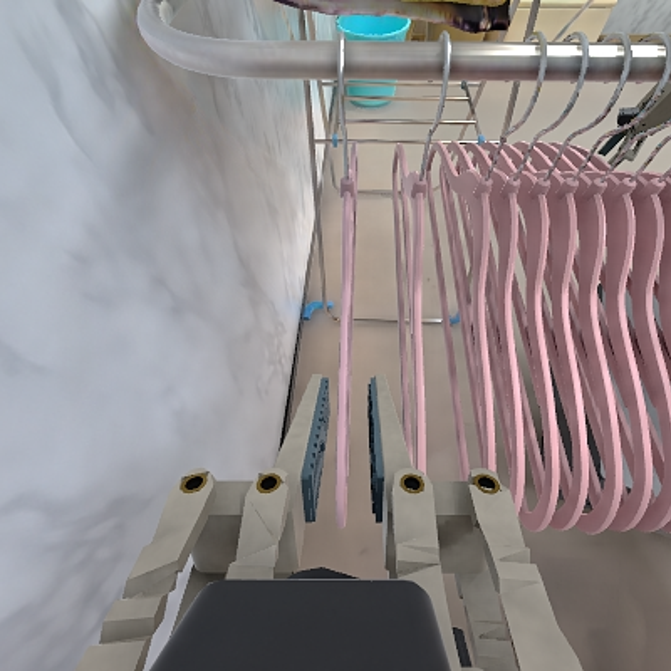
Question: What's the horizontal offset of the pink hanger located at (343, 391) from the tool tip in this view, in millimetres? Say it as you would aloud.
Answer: Left six millimetres.

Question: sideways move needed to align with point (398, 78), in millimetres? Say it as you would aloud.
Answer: Right twenty-five millimetres.

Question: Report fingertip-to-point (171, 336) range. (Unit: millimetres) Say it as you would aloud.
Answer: Three hundred twenty millimetres.

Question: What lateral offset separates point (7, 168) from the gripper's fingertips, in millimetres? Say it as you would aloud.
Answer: Left two hundred seventeen millimetres.

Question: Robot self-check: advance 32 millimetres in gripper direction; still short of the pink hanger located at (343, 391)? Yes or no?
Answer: Yes.

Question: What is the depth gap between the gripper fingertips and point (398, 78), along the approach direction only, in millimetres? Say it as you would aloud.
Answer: Eighty-three millimetres.

